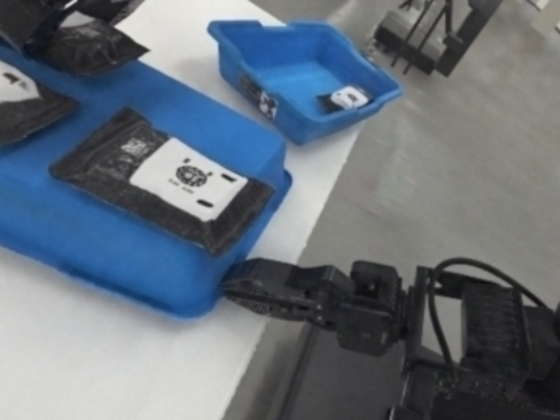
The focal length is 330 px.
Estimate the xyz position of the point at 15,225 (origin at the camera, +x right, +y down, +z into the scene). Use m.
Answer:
(-0.195, 0.013, 0.325)

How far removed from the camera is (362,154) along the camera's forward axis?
1.91 m

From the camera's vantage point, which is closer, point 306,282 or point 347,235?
point 306,282

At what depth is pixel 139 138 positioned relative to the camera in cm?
29.6

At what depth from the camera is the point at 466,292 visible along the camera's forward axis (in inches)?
10.74

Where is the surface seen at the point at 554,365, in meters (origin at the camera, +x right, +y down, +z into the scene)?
(0.238, 0.138, 0.229)

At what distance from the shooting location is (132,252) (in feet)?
0.99

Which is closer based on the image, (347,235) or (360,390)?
(360,390)

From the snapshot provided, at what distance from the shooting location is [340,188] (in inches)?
65.50

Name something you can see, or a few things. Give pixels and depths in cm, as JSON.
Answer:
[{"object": "black packet", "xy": [86, 46], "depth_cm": 33.9}]

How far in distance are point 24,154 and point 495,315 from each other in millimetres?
396

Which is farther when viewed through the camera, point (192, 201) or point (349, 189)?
point (349, 189)

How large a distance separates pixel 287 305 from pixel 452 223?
1.77m

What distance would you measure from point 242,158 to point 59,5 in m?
0.16

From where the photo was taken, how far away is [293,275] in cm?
30.9

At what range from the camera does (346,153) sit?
1.896 feet

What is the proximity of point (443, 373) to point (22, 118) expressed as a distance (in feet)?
1.21

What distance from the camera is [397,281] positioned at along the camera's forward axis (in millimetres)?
285
